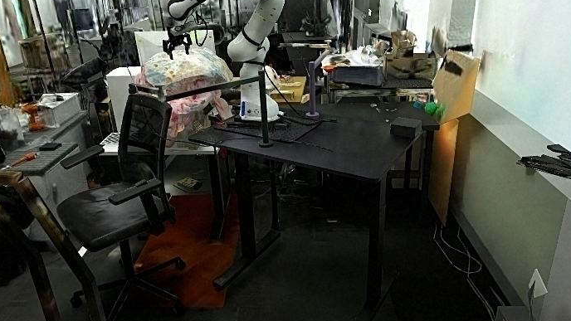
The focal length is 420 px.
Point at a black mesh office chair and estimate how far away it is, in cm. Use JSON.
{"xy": [140, 167], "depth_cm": 229.6}
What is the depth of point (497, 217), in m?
2.326
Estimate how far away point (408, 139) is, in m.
1.886
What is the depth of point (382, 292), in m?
2.181
